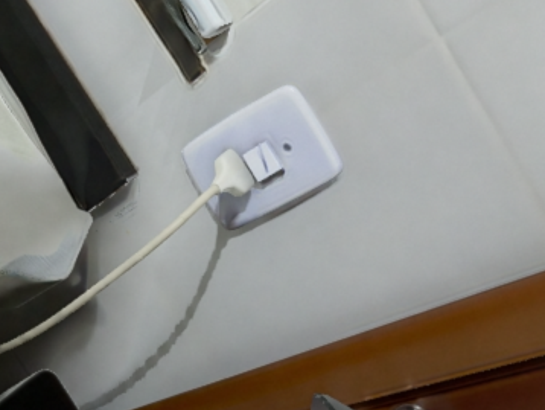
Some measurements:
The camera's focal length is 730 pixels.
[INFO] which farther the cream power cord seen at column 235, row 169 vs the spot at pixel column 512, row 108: cream power cord seen at column 235, row 169
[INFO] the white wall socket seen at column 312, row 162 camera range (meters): 0.549
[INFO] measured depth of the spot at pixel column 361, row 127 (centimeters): 53.0
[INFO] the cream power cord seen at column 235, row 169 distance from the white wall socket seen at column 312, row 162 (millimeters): 58
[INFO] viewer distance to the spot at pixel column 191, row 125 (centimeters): 59.2
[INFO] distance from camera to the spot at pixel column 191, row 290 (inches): 25.9
